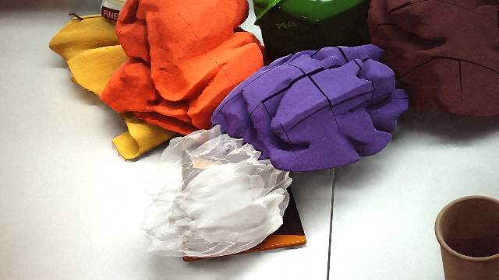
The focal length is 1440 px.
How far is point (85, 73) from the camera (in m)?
1.59
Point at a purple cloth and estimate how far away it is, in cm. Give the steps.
Position in the image: (332, 93)
Edges: (220, 129), (407, 91)
Size in the image = sqrt((407 - 220)^2 + (129 - 91)^2) = 191 px
Actual size: about 20.3 cm
Depth = focal length * actual size / size in the image = 1440 * 20.3 / 191 = 153.0 cm
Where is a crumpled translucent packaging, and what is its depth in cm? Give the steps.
Position in the image: (205, 207)
Edges: (148, 185), (289, 201)
Size in the image = sqrt((289 - 148)^2 + (201 - 185)^2) = 142 px
Actual size: about 14.6 cm
Depth = focal length * actual size / size in the image = 1440 * 14.6 / 142 = 148.1 cm
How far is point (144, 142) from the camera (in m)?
1.53
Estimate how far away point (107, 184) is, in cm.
151.1
